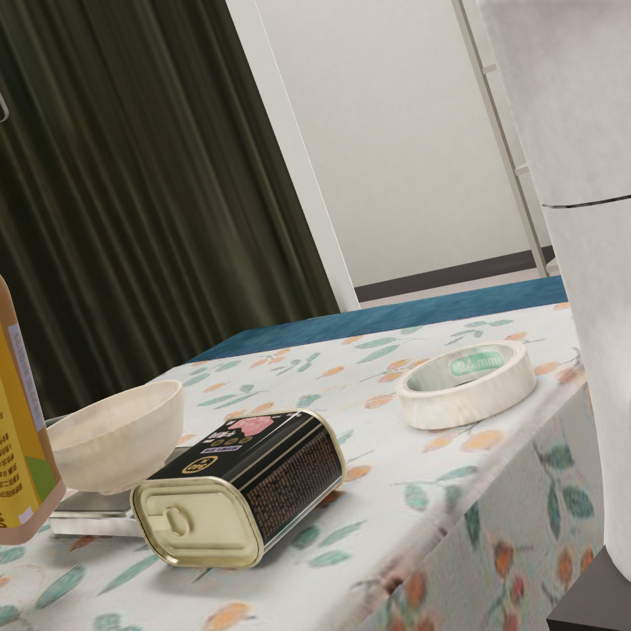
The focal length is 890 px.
### how long is the thing, the black can at [273, 482]
Reply in plain English.
Best guess, 129 mm.

### Looking at this photo, what's the depth of the black can at [273, 482]? Reply in plain English.
About 488 mm from the camera.

